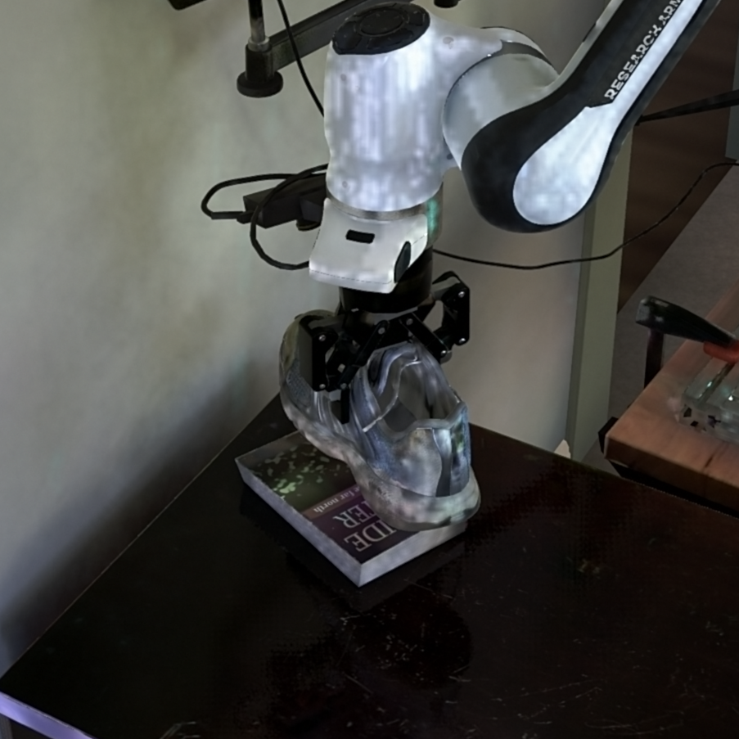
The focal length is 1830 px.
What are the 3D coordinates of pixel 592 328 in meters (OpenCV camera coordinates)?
(0.328, -0.060, 2.695)

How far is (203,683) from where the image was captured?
56.85 inches

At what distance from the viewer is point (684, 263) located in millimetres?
3259

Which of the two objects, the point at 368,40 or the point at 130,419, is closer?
the point at 368,40

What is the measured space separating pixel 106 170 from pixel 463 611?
46.4 cm

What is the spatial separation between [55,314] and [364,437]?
10.63 inches

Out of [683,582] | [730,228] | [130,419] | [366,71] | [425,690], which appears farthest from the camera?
[730,228]

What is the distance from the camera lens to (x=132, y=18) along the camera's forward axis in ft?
4.778

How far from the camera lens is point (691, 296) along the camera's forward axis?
3180mm

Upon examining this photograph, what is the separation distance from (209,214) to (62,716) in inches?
16.02

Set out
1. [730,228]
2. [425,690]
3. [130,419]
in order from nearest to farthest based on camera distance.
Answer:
[425,690]
[130,419]
[730,228]

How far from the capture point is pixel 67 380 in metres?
1.524

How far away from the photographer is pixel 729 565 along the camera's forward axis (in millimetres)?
1549

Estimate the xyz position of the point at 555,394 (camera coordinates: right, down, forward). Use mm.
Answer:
(273, 36, 2682)

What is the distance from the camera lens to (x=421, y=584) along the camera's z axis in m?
1.531

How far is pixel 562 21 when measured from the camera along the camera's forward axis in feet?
7.480

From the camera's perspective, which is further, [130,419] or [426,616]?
[130,419]

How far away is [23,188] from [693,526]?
0.640m

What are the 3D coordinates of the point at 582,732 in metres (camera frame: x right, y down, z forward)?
(0.163, 0.279, 1.405)

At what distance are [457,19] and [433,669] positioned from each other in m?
0.830

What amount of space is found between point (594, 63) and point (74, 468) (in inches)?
23.92

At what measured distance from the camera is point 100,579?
1.535 meters

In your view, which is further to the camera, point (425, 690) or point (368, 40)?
point (425, 690)
